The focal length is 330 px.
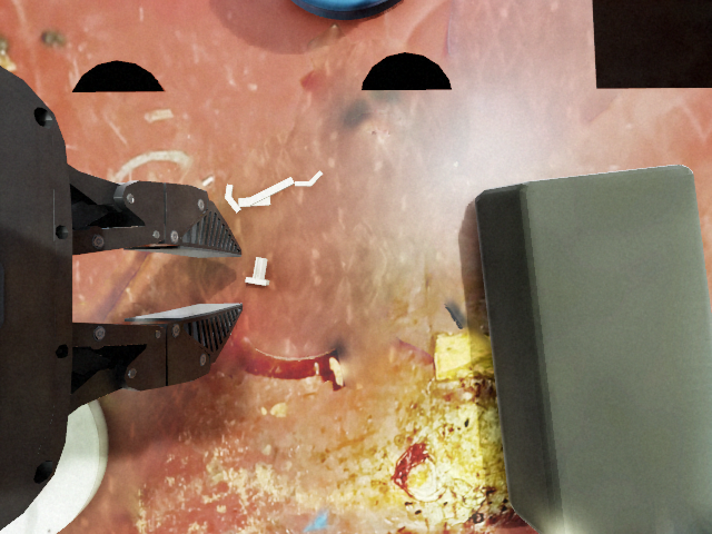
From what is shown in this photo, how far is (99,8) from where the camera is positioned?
247 millimetres

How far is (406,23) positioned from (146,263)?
25.7 cm

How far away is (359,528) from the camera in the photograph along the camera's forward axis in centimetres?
23.4

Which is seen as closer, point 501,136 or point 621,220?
point 621,220

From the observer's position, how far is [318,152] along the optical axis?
0.789 ft

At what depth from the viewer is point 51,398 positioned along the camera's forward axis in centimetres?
6.5

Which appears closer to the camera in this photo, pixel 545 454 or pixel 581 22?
pixel 545 454

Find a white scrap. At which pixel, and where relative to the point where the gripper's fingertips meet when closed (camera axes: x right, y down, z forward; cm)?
(283,184), offset (3.1, -6.8, 3.5)

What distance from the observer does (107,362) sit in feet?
0.35

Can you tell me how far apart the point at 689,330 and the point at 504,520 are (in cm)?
16.9

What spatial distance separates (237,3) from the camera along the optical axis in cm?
24.4

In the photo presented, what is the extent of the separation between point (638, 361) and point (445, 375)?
108 millimetres

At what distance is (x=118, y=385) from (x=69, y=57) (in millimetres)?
276

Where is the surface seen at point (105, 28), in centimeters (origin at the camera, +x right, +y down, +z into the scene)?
(-18.7, -17.7, 24.7)

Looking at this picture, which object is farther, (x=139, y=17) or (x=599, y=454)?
(x=139, y=17)

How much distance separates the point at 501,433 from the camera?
22.6cm

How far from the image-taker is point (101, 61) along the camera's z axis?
246 mm

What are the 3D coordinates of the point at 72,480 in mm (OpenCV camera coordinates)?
(-194, 146, 228)
